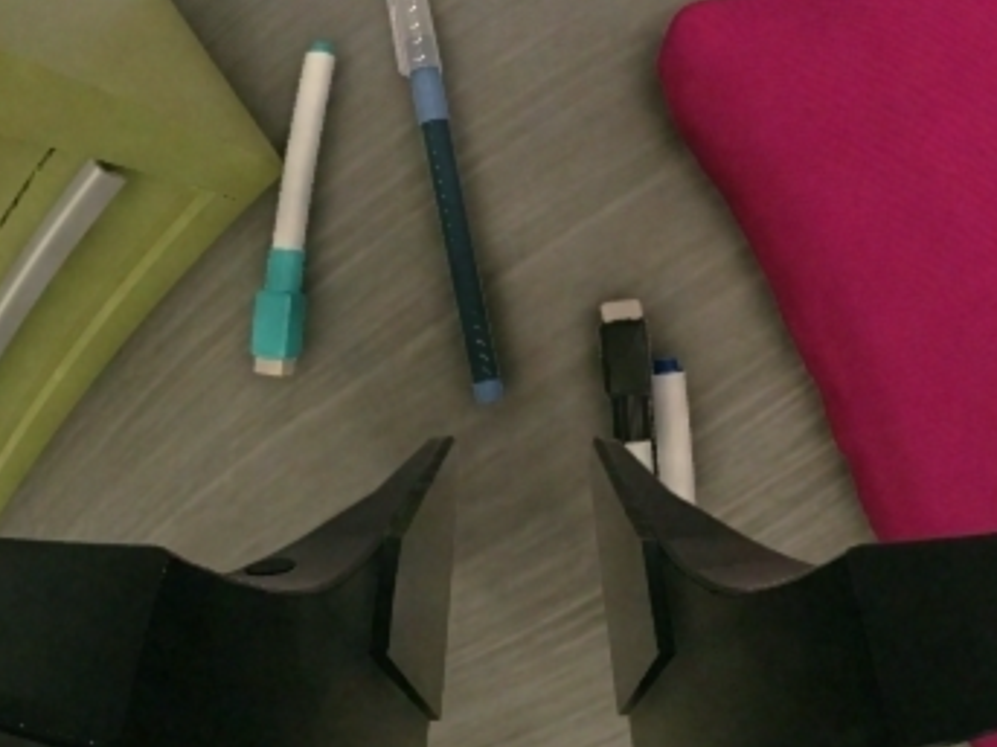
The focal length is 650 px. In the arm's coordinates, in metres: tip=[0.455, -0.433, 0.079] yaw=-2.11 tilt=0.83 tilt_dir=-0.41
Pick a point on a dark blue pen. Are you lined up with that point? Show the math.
Dark blue pen: pixel (478, 341)
Going straight down, the gripper lands at: (548, 403)
Error right in the picture ≈ -0.019 m
Error up in the picture ≈ 0.019 m
Picture right, in the arm's axes = (cos(yaw), sin(yaw)) = (cos(-2.11), sin(-2.11)) = (-0.513, -0.858)
Picture up, in the arm's axes = (-sin(yaw), cos(yaw)) = (0.858, -0.513)
Move = error right · picture right + error up · picture up = -0.019 · (-0.513, -0.858) + 0.019 · (0.858, -0.513) = (0.026, 0.007) m
Target = tip + move = (0.455, -0.433) + (0.026, 0.007) = (0.481, -0.426) m
Distance to move = √(0.026² + 0.007²) = 0.027 m
Lined up (within 0.02 m)? 0.027 ≥ 0.02, so no
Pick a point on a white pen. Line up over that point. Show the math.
White pen: pixel (667, 396)
Going straight down, the gripper lands at: (548, 403)
Error right in the picture ≈ 0.034 m
Error up in the picture ≈ 0.003 m
Picture right, in the arm's axes = (cos(yaw), sin(yaw)) = (cos(-2.11), sin(-2.11)) = (-0.513, -0.858)
Picture up, in the arm's axes = (-sin(yaw), cos(yaw)) = (0.858, -0.513)
Move = error right · picture right + error up · picture up = 0.034 · (-0.513, -0.858) + 0.003 · (0.858, -0.513) = (-0.015, -0.031) m
Target = tip + move = (0.455, -0.433) + (-0.015, -0.031) = (0.440, -0.464) m
Distance to move = √((-0.015)² + (-0.031)²) = 0.034 m
Lined up already (within 0.02 m)? 0.034 ≥ 0.02, so no
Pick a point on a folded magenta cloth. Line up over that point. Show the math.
Folded magenta cloth: pixel (911, 123)
Going straight down, the gripper lands at: (548, 403)
Error right in the picture ≈ 0.102 m
Error up in the picture ≈ 0.079 m
Picture right, in the arm's axes = (cos(yaw), sin(yaw)) = (cos(-2.11), sin(-2.11)) = (-0.513, -0.858)
Picture up, in the arm's axes = (-sin(yaw), cos(yaw)) = (0.858, -0.513)
Move = error right · picture right + error up · picture up = 0.102 · (-0.513, -0.858) + 0.079 · (0.858, -0.513) = (0.015, -0.128) m
Target = tip + move = (0.455, -0.433) + (0.015, -0.128) = (0.470, -0.561) m
Distance to move = √(0.015² + (-0.128)²) = 0.129 m
Lined up already (within 0.02 m)? 0.129 ≥ 0.02, so no
